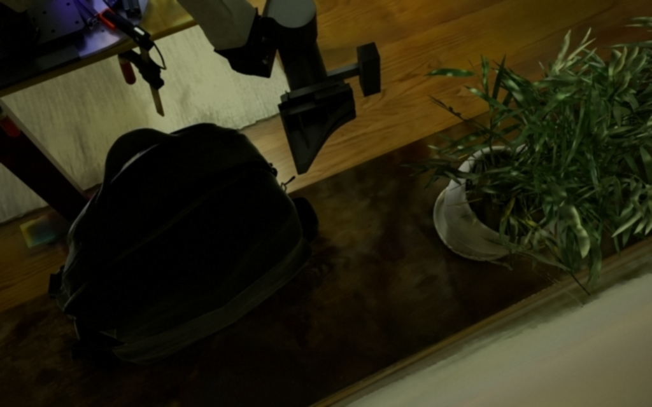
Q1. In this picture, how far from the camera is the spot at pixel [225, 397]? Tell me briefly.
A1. 36.8in.

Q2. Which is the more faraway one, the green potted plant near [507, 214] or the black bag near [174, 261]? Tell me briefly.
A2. the green potted plant

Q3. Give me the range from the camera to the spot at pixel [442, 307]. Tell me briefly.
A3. Close to 39.9in.

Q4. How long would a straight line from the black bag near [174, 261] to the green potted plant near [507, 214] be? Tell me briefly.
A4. ~17.4in

